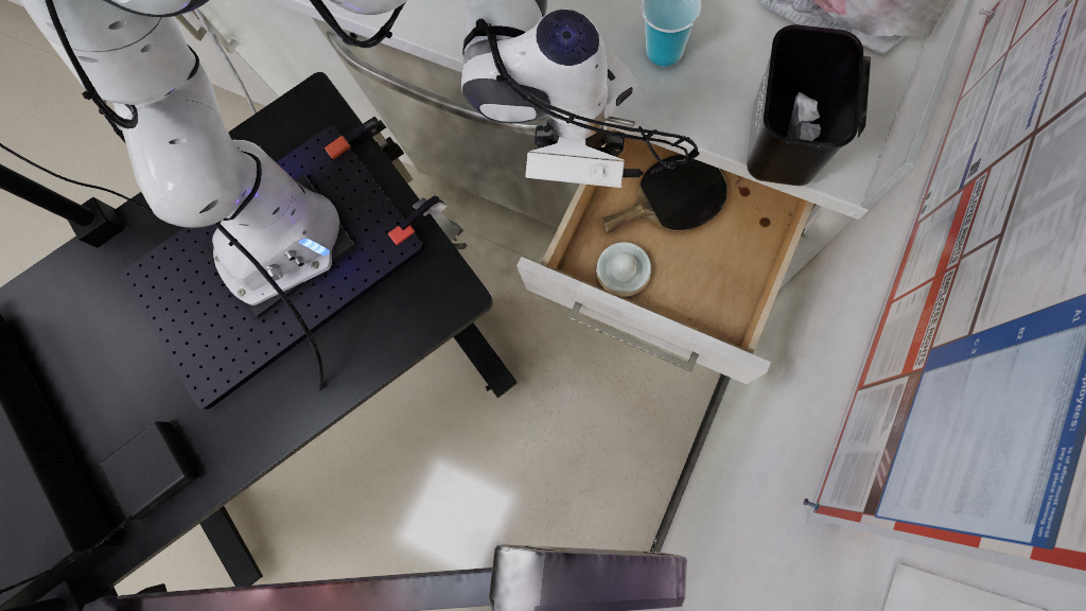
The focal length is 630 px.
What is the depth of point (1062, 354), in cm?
38.4
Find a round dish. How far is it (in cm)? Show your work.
Pixel: (618, 265)
Opposite edges: (599, 256), (648, 281)
Size in the image = sqrt((648 - 599)**2 + (281 - 256)**2) = 55 px
True size ~ 10.1 cm
Depth = focal length * true size / size in the image = 630 * 10.1 / 55 = 115.7 cm
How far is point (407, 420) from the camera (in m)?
1.869
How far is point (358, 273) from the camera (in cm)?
107.3
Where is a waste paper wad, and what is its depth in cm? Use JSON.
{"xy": [803, 107], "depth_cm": 97.2}
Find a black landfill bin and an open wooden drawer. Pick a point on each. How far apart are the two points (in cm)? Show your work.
Black landfill bin: pixel (833, 77), depth ~ 98.4 cm
Open wooden drawer: pixel (732, 292), depth ~ 116.7 cm
Gap across the image ~ 34.7 cm
Depth gap = 116.7 - 98.4 = 18.3 cm
Straight-line distance = sqrt(gap across the image**2 + depth gap**2) = sqrt(34.7**2 + 18.3**2) = 39.2 cm
